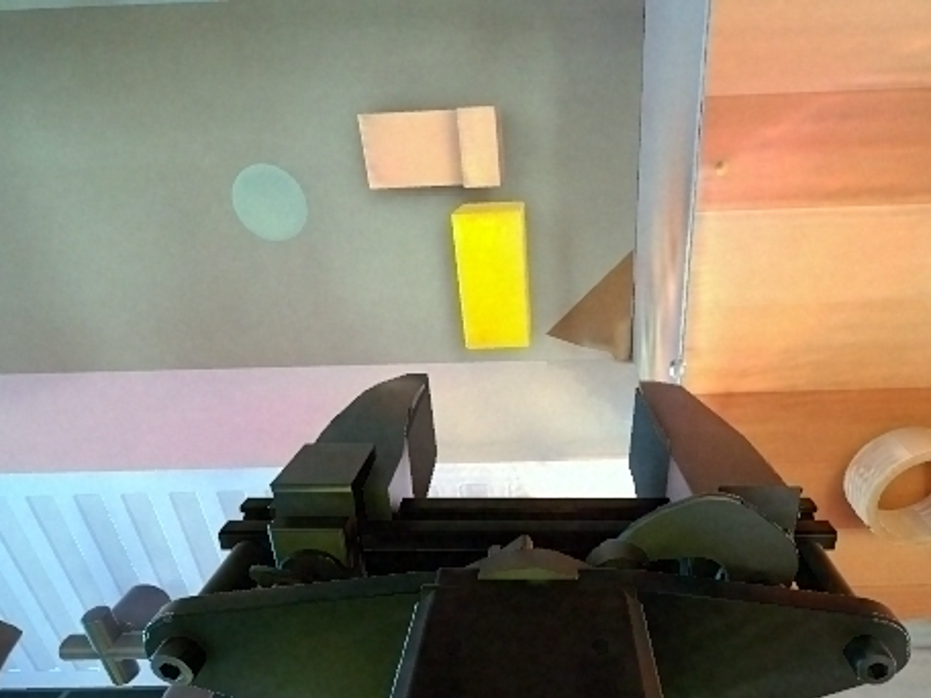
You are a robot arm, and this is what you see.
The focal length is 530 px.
the yellow block seen at 505,266 length:
6.2 cm
which farther the yellow block seen at 505,266 vs the wooden ring:
the yellow block
the yellow block seen at 505,266 measured width:
3.0 cm
depth to the plain wooden block seen at 417,150:
22.0 cm
the yellow block seen at 505,266 to the wooden ring seen at 870,478 dist:
15.6 cm
